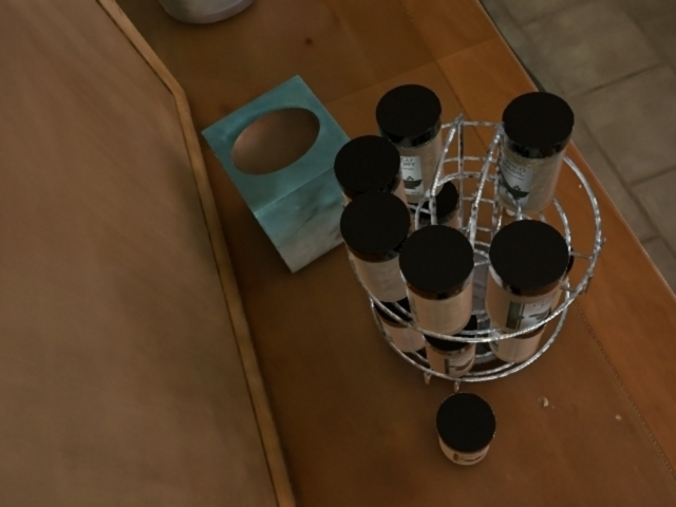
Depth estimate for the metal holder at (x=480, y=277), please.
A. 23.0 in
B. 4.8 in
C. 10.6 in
A
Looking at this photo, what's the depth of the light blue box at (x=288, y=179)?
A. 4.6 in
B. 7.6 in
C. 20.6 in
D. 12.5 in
C
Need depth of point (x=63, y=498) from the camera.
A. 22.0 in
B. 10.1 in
B
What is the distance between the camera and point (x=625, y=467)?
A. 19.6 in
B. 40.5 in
A
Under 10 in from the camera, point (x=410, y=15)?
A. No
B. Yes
A
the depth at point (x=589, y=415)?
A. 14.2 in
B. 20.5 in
B
